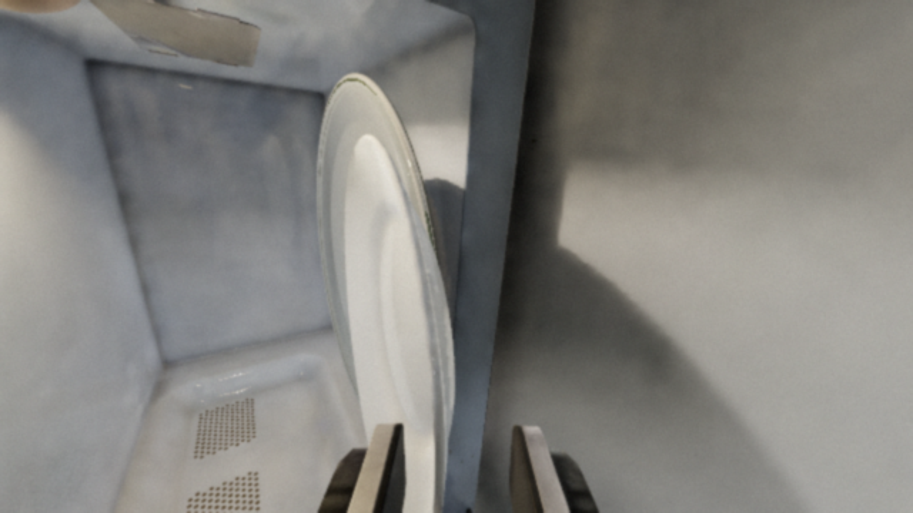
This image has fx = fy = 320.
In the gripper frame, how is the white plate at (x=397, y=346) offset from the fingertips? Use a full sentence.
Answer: Go 35 millimetres to the left, 23 millimetres down and 102 millimetres forward.
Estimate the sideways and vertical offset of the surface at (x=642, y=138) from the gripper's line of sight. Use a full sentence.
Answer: The horizontal and vertical correction to target the surface at (x=642, y=138) is 67 millimetres to the right and 85 millimetres up.
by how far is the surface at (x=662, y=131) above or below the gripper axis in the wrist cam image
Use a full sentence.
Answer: In the tool frame, the up-or-down offset from the tool line to the surface at (x=662, y=131) is 87 millimetres up.
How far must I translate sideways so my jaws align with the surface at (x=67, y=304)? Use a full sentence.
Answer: The left/right gap between the gripper fingers and the surface at (x=67, y=304) measures 220 millimetres to the left.
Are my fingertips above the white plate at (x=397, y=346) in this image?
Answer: No.
